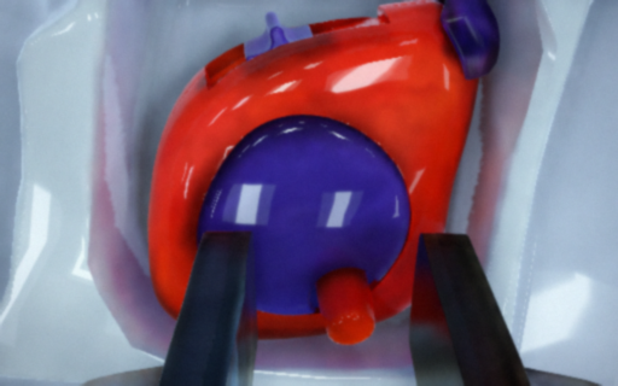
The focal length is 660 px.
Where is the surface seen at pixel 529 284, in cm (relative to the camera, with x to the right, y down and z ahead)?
(3.8, 1.6, 11.4)

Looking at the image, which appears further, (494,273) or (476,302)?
(494,273)

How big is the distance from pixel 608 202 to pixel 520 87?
2.8 cm

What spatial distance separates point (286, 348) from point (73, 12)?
0.07m

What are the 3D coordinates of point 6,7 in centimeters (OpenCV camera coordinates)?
(-5.5, -3.4, 11.9)

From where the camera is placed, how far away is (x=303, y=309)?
0.367 feet

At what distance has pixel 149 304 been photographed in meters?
0.12

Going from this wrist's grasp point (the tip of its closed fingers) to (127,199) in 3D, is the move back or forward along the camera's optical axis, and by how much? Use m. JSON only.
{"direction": "forward", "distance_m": 0.020}

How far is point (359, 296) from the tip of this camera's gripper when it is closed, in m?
0.006

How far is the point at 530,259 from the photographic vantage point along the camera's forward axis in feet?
0.37

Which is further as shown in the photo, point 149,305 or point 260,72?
point 149,305

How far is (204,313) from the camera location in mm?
79

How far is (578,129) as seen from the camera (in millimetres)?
105

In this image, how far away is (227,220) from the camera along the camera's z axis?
102mm

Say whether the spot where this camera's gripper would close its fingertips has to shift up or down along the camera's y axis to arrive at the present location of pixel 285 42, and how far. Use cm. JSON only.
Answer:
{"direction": "up", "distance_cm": 3.6}

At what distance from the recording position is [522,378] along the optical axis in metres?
0.07

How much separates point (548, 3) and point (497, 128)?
21mm

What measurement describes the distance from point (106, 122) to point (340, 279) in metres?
0.04

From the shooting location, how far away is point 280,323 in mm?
115

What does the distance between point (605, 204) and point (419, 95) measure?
0.125 feet

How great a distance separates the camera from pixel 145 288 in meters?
0.12

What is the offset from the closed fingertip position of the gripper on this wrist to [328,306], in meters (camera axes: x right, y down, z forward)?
(-0.001, 0.004, 0.003)

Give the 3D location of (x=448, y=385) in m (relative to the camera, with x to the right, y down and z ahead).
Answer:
(0.016, 0.023, 0.077)
